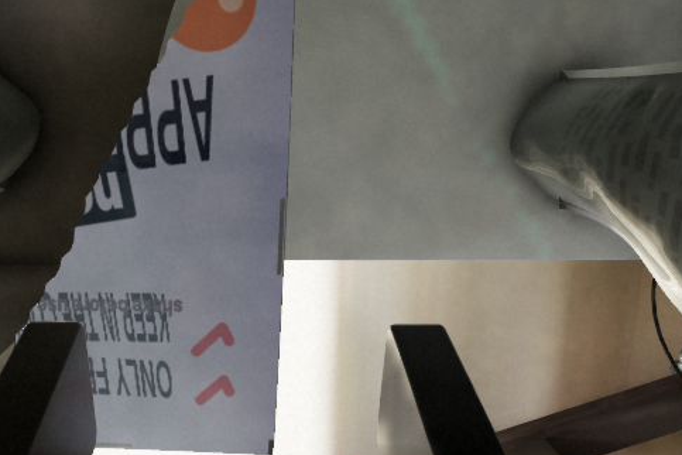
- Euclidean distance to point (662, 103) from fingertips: 17.5 centimeters
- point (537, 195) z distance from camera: 27.6 centimeters
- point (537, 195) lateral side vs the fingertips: right
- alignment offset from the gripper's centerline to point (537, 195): 12.8 centimeters to the right / 4.8 centimeters down
